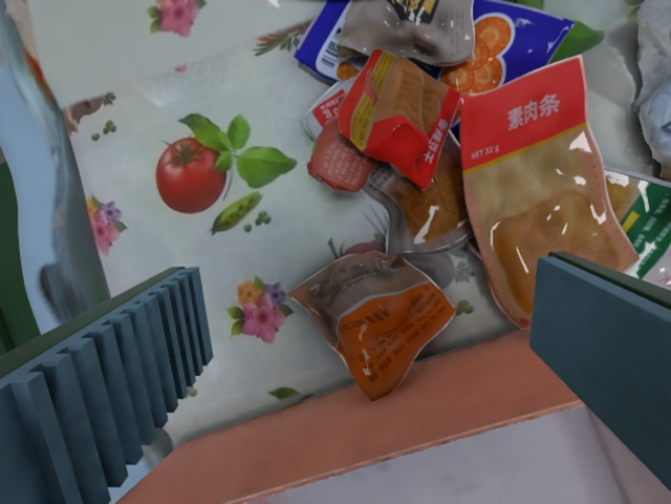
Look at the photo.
Q: distance camera the spot at (209, 158)
I need it in cm. Reply in plain English.
A: The depth is 29.0 centimetres.
Q: how far the orange snack packet @ (386, 323) from the red clear packet @ (514, 150)
I need it in cm. Reply in plain English.
A: Roughly 13.7 centimetres in a straight line.
Q: Guess how far the red yellow packet @ (408, 110) is from the lens. I need it in cm. Reply in plain English.
A: Approximately 19.9 centimetres.
Q: What's the camera's distance to the spot at (489, 113)? I need it in cm. Reply in plain English.
A: 19.5 centimetres from the camera.
Q: Looking at this photo, would you say the red clear packet @ (514, 150) is nearer to the camera than the spot at (380, 200)?
A: Yep
Q: Less than 20 centimetres from the camera: is that where the spot at (259, 189) is?
A: Nope
Q: Give the depth of the orange snack packet @ (386, 323) relative to the camera. I need it in cm. Reply in plain English.
A: Approximately 23.1 centimetres.
Q: Tell me how far into the scene the spot at (601, 37) sits, measured from the camera. I need it in cm. Reply in plain English.
A: The camera is 23.3 centimetres from the spot at (601, 37).
